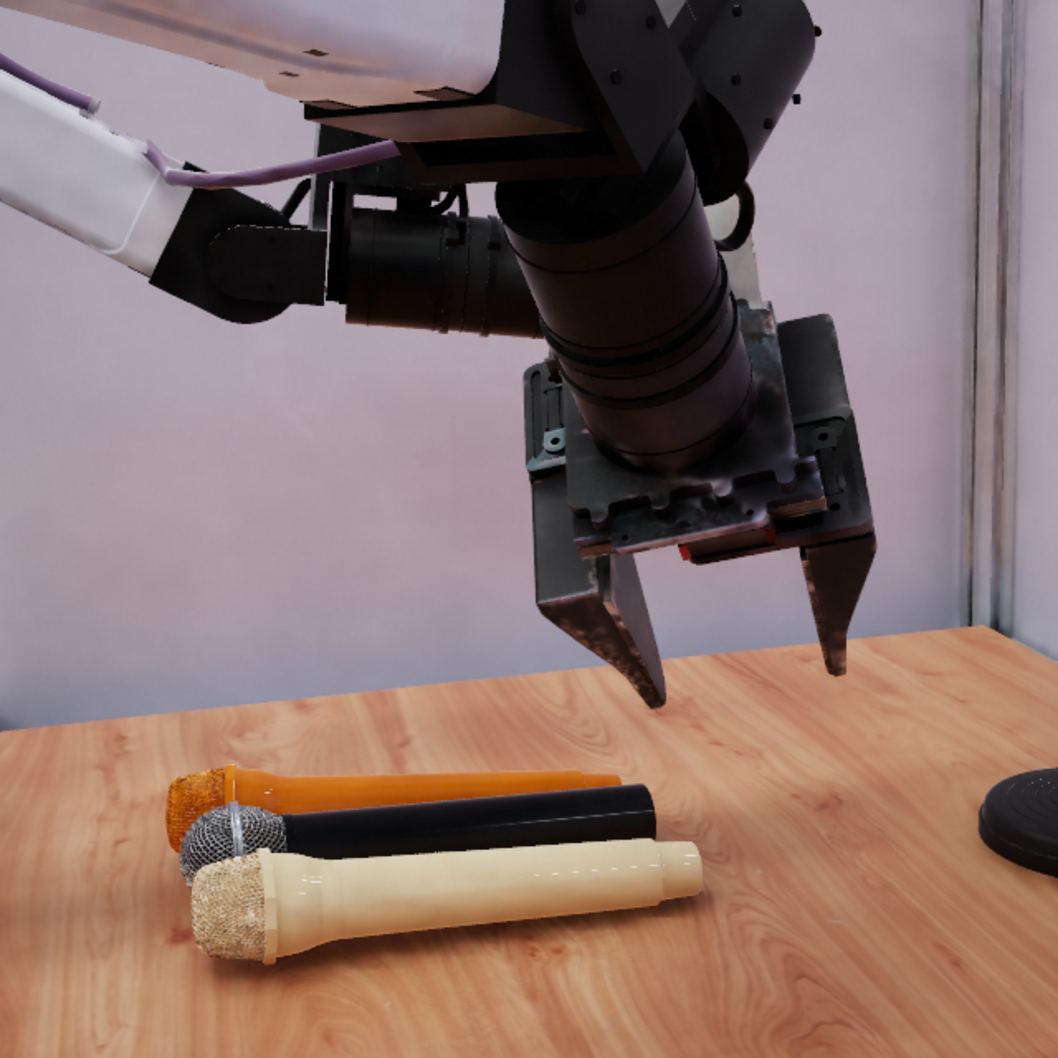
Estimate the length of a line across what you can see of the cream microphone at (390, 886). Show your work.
Real size ~ 23.4 cm
Edges: (191, 917), (689, 841)
Size in the image = sqrt((689 - 191)**2 + (917 - 841)**2) = 504 px
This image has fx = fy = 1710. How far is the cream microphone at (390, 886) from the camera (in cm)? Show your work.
Distance from the camera = focal length * real size / size in the image = 1710 * 23.4 / 504 = 79.4 cm
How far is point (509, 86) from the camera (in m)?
0.414
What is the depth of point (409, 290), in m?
0.816
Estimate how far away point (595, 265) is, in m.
0.477
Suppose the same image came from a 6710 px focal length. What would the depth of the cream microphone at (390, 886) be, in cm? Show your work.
Distance from the camera = focal length * real size / size in the image = 6710 * 23.4 / 504 = 311.5 cm
